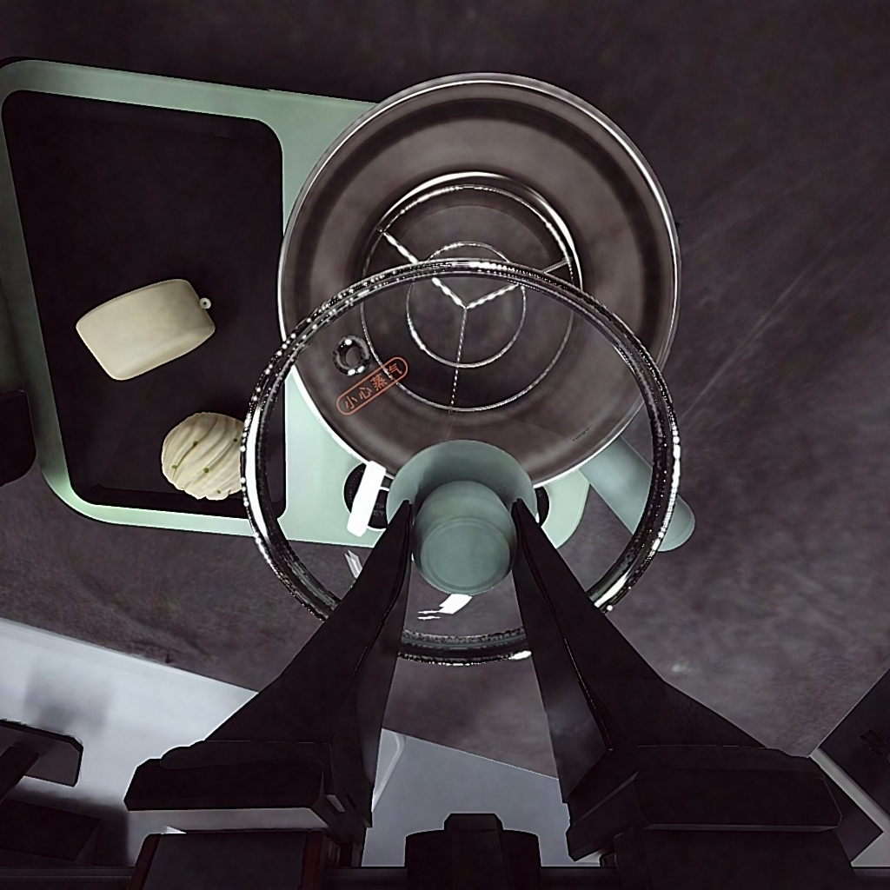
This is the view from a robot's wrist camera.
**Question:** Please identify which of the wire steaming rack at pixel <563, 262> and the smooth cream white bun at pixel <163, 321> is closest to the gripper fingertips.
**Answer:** the wire steaming rack

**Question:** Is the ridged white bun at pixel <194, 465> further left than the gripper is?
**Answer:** yes

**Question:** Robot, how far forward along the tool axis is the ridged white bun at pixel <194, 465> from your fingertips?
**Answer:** 94 mm

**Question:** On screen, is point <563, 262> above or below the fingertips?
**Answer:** above

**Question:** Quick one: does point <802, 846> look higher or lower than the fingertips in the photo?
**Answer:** lower

